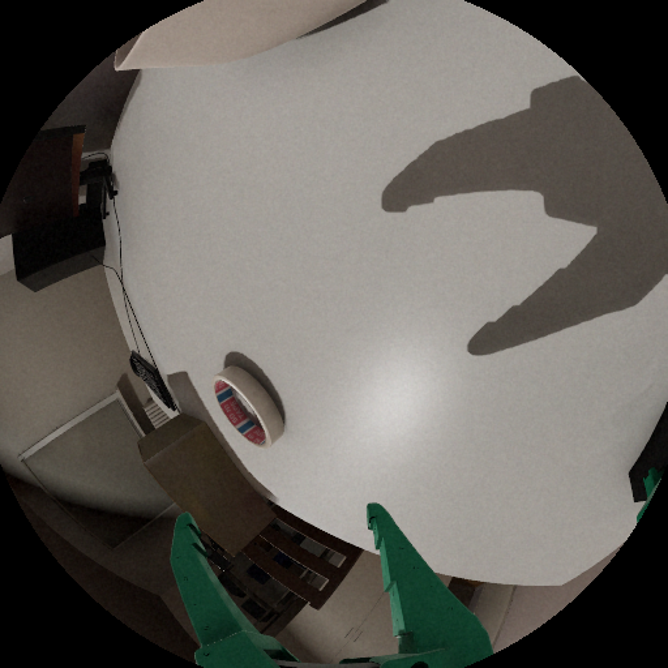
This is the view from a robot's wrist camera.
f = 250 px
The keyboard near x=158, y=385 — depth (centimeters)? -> 54.3 cm
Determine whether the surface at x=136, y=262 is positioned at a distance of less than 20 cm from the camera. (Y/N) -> N
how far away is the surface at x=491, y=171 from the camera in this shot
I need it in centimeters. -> 6.6 cm
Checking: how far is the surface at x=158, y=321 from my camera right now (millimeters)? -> 352 mm
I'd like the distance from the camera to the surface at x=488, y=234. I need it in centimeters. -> 7.7 cm
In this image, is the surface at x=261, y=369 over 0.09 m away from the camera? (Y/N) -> Y
